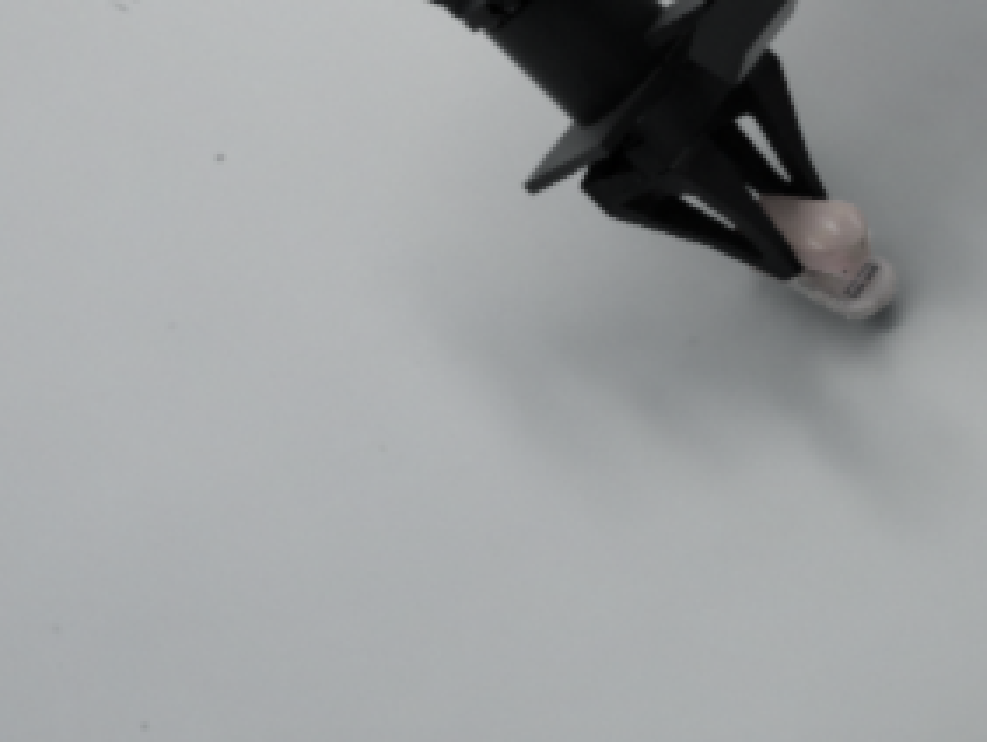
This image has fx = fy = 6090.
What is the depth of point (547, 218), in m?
2.48
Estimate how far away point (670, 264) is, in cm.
244.7
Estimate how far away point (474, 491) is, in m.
2.38
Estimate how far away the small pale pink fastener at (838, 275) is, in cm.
237.7
